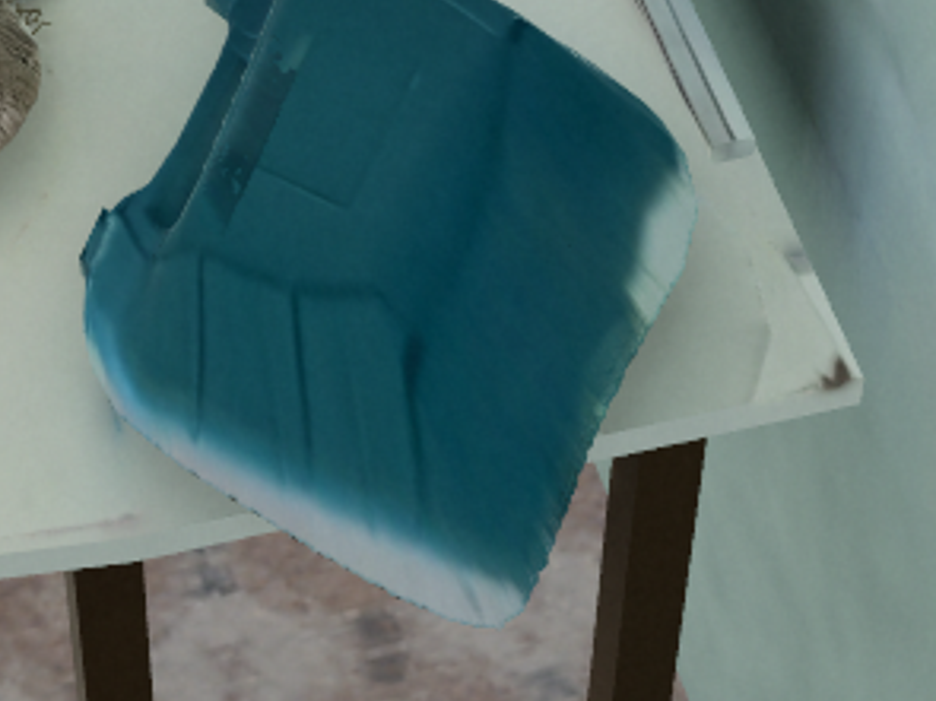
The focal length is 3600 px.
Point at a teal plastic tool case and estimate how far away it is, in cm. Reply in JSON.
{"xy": [347, 255], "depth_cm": 159.5}
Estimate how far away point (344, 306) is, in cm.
158.5
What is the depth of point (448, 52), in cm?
166.8
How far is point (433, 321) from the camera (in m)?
1.586
